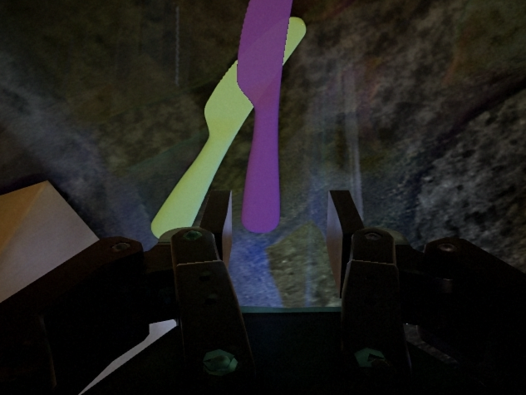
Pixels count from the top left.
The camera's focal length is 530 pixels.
how far ahead along the gripper direction is the yellow-green plastic knife at pixel x=227, y=120
(A) 99 mm
(B) 193 mm

A

Range to the plastic knife at pixel x=258, y=189?
(A) 200 mm
(B) 301 mm

B

sideways + vertical offset from gripper axis to the yellow-green plastic knife at pixel x=227, y=120
(A) right 24 mm, then up 10 mm
(B) left 24 mm, then up 10 mm

B

vertical gripper-frame offset to the point at x=11, y=263?
(A) down 60 mm
(B) up 60 mm

A

Along the direction of approach, how far does the point at x=74, y=238 lie ahead of the tips?
(A) 323 mm
(B) 197 mm
(C) 120 mm
(D) 73 mm

C

Would you say the end effector should go up or down, in its camera view, to point directly at the point at x=27, y=273?
(A) up
(B) down

B

